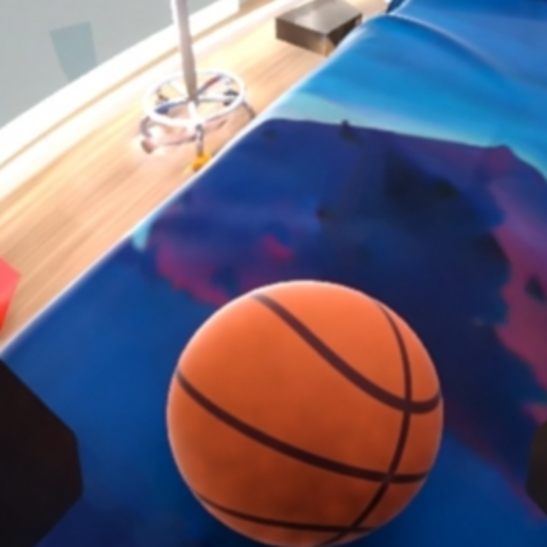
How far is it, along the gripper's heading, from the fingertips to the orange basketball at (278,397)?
0.9 cm

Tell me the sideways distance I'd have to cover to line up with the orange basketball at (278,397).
Left 0.4 cm

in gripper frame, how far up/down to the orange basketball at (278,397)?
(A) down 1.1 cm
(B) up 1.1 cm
B

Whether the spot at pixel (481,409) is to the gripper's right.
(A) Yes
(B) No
A

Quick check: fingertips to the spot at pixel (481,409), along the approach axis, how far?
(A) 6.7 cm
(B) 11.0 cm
A

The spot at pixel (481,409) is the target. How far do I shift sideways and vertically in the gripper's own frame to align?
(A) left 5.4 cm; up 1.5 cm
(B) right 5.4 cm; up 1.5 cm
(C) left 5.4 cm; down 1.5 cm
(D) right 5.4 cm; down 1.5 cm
D

